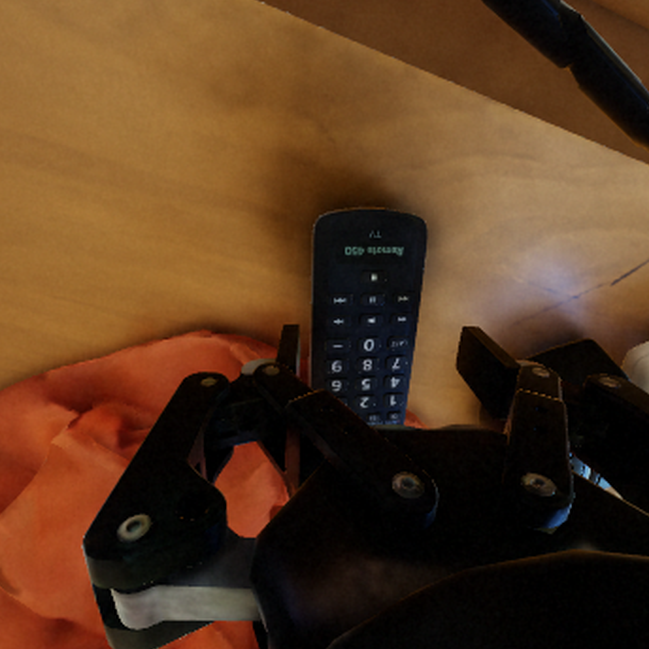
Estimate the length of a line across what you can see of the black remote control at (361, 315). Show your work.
Physical size ≈ 5.1 cm
Edge pixels: (309, 310), (418, 321)
Apparent size = sqrt((418 - 309)^2 + (321 - 310)^2) = 110 px
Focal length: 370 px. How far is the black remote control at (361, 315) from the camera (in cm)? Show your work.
Distance from the camera = focal length * physical size / apparent size = 370 * 5.1 / 110 = 17.2 cm
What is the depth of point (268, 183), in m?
0.16
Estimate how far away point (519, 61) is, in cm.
32.7
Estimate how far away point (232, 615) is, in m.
0.07
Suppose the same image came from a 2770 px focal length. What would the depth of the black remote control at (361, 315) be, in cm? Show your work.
Distance from the camera = focal length * physical size / apparent size = 2770 * 5.1 / 110 = 128.4 cm
